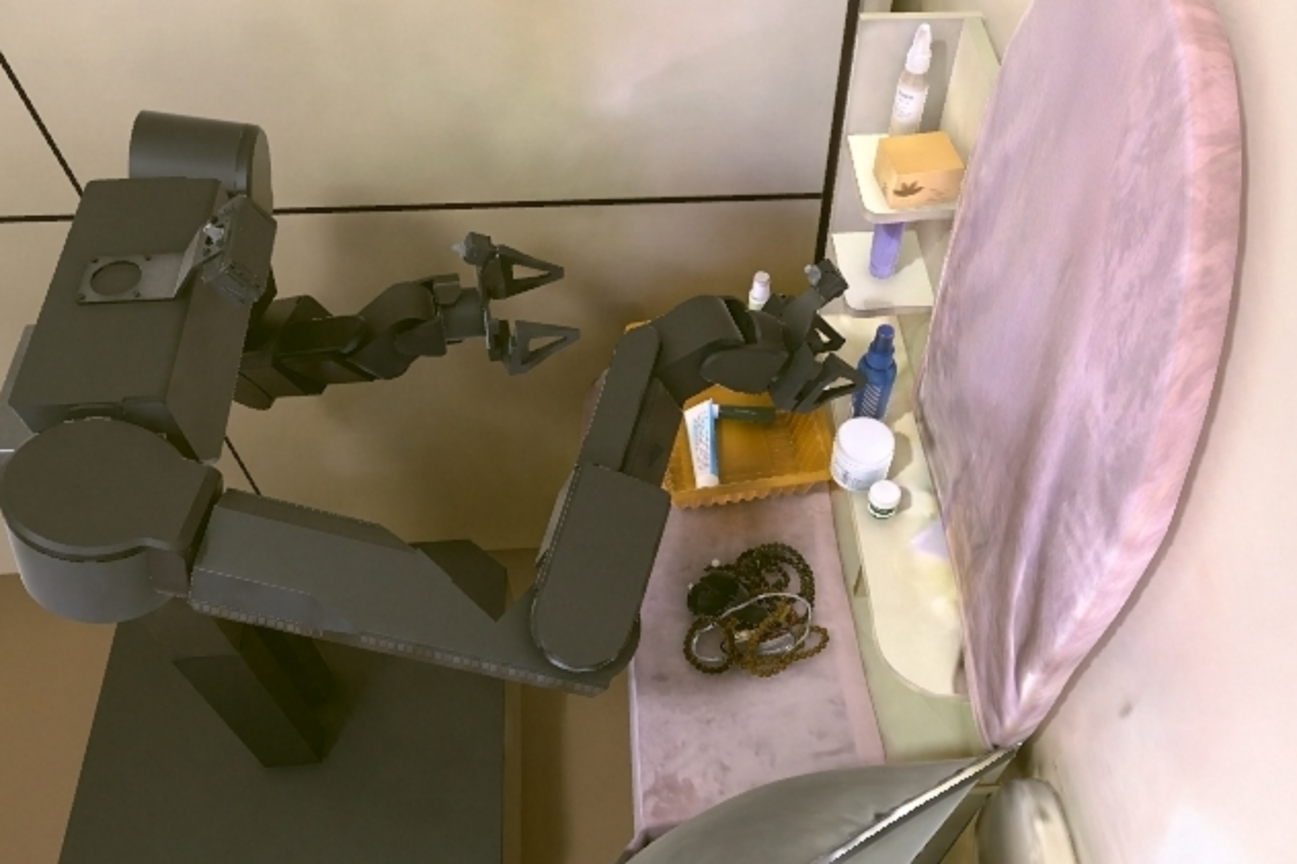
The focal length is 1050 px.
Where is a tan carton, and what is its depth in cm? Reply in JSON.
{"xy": [922, 177], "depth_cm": 96.6}
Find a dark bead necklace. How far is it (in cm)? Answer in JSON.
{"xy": [756, 561], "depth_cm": 116.3}
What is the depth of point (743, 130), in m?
1.291
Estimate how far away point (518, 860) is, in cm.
163.9
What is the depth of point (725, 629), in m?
1.088
